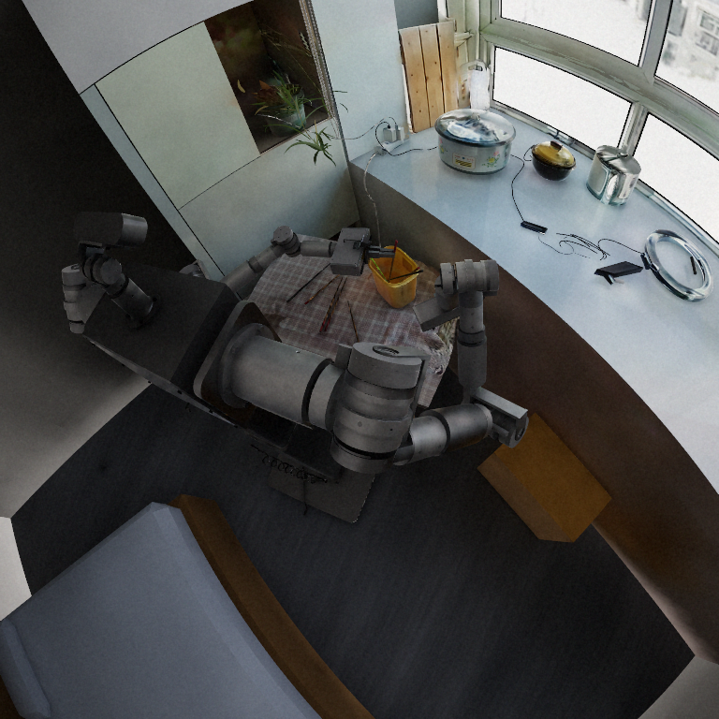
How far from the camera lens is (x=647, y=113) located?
0.784 m

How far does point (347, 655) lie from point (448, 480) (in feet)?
3.226

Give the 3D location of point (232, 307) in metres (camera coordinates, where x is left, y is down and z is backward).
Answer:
(0.198, -0.081, -0.543)

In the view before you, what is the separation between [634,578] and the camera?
1.206 metres

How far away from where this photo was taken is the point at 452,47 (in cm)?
103.4

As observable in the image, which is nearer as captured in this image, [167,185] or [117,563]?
[167,185]

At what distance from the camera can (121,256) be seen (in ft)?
4.610

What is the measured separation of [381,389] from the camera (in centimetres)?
43.8

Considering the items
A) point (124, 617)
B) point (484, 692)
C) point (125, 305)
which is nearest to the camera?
point (125, 305)

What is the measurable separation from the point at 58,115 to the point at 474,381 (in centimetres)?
161.6

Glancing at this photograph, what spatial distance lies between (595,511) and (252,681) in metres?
1.396

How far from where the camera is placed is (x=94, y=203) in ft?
3.740

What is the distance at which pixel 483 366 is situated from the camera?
0.702 m

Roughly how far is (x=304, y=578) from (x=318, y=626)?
0.256m

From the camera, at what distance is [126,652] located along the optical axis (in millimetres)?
961

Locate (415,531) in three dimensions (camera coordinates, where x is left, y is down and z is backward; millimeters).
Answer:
(-254, 785, -1529)

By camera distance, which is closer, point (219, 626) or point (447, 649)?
point (219, 626)
